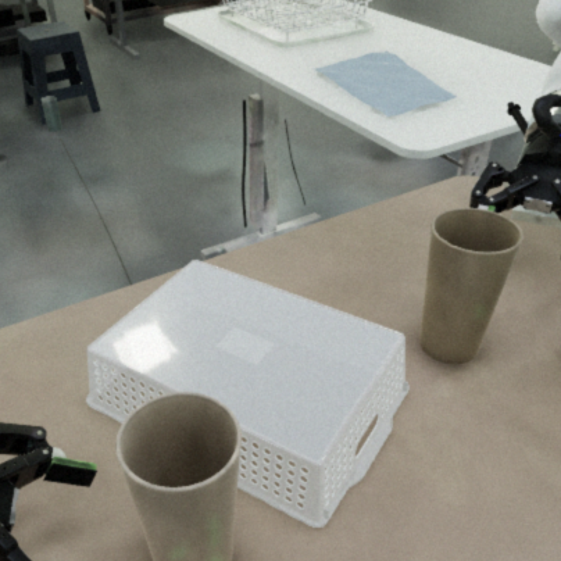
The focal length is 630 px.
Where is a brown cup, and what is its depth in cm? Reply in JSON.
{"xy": [456, 277], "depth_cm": 63.3}
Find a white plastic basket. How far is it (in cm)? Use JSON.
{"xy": [302, 413], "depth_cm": 56.6}
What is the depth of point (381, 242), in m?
0.913
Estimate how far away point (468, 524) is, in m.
0.555
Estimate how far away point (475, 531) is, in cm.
54.9
